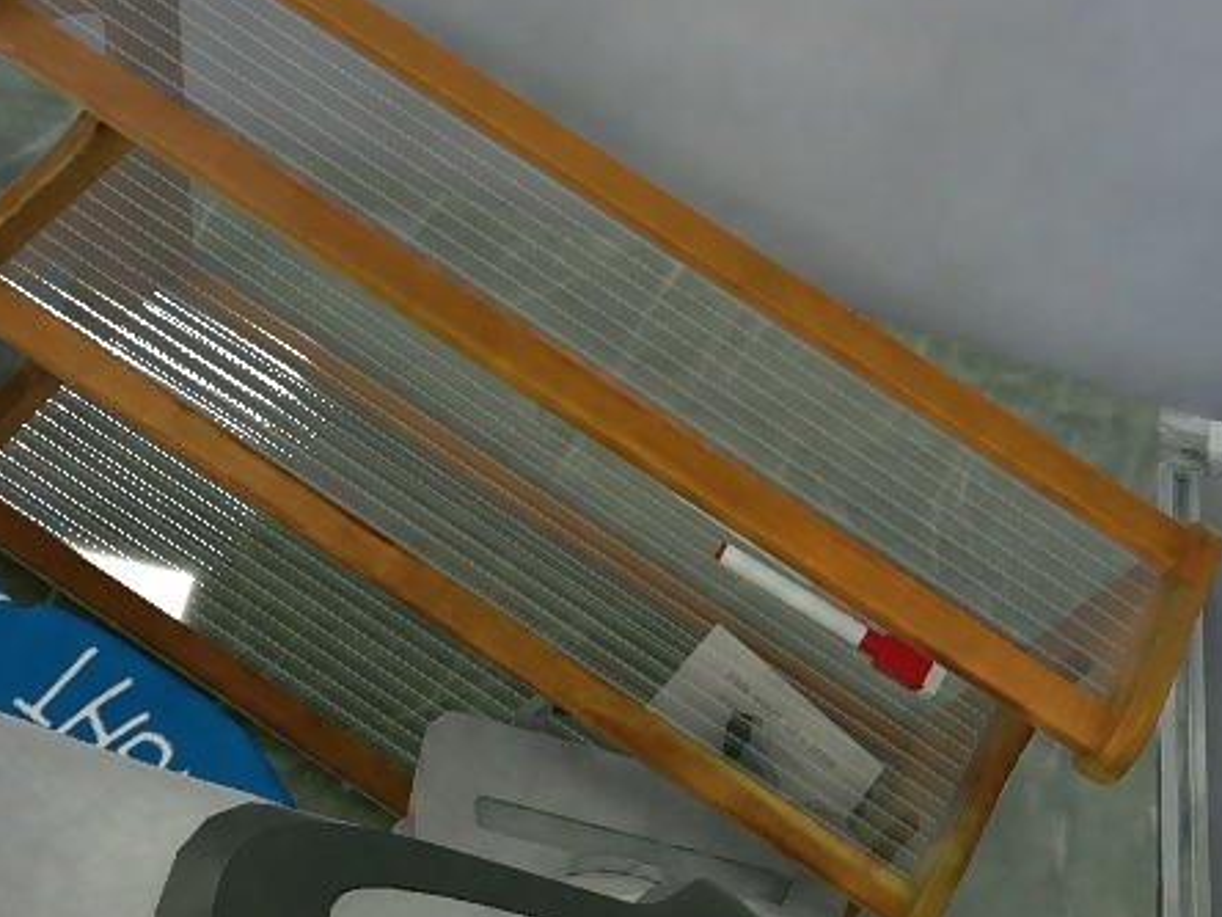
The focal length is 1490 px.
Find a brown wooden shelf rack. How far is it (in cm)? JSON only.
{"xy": [345, 508], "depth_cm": 63.0}
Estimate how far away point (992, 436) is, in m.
0.558
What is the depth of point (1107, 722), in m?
0.514
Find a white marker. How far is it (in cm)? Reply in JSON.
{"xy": [854, 634], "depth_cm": 65.3}
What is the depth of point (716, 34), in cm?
76.0
